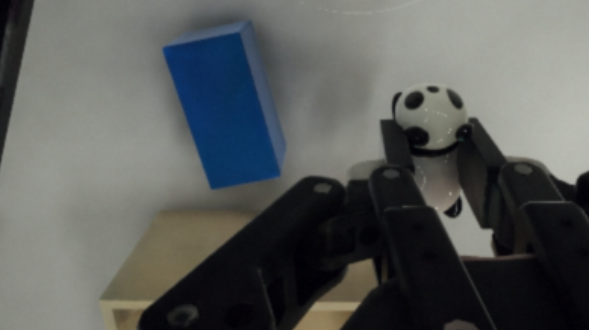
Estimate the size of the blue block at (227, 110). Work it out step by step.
True size ≈ 6.3 cm
Edge pixels: (205, 29), (248, 182)
Apparent size = sqrt((248 - 205)^2 + (182 - 29)^2) = 159 px
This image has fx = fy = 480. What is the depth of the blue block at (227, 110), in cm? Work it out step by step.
Distance = focal length * true size / apparent size = 480 * 6.3 / 159 = 19.0 cm
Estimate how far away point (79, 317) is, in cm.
26.0
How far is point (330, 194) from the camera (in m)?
0.118
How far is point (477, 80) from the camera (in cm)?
21.2
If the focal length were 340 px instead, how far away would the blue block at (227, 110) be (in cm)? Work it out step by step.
Distance = focal length * true size / apparent size = 340 * 6.3 / 159 = 13.5 cm
